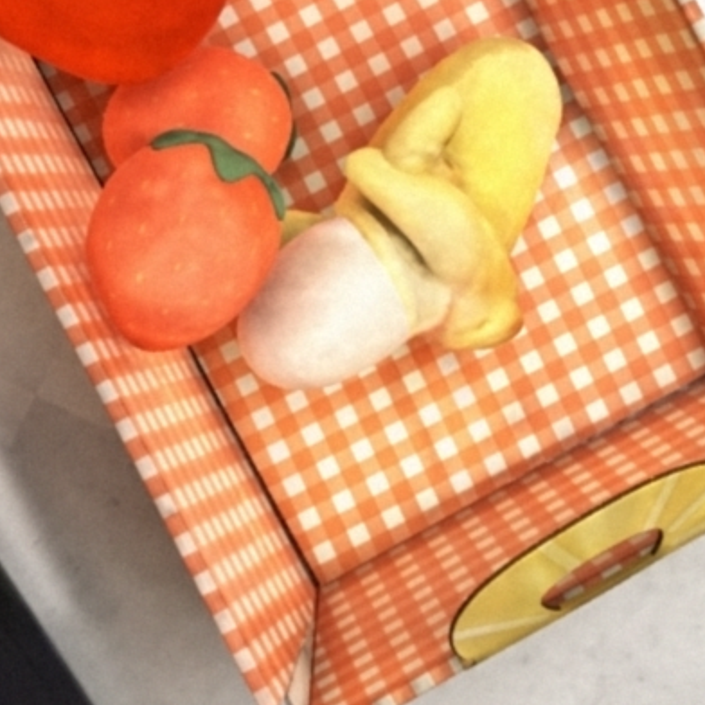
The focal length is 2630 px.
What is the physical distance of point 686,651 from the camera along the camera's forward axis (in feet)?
2.460

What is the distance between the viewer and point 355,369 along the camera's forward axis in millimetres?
684

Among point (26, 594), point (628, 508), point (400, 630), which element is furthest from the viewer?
point (26, 594)

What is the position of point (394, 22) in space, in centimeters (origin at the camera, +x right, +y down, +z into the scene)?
(1.2, -9.4, 75.0)

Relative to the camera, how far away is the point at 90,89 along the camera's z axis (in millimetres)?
747

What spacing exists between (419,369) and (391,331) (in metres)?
0.064

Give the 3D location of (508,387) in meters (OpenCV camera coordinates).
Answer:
(0.044, 0.010, 0.746)

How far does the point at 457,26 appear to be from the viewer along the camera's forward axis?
0.751 meters

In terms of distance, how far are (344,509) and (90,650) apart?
0.082 metres

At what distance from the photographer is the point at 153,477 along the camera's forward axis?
25.48 inches

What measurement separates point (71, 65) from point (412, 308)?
0.111 metres

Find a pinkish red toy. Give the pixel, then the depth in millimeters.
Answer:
(187, 272), 657 millimeters

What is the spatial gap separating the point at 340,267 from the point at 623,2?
0.337 ft

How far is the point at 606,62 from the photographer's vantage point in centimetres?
72.0

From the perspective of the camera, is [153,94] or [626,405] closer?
[153,94]

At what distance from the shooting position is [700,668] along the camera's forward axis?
29.51 inches

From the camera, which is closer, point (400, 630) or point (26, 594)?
point (400, 630)

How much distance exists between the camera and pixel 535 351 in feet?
2.449

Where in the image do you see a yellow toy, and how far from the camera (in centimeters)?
(331, 283), 67.4 centimeters
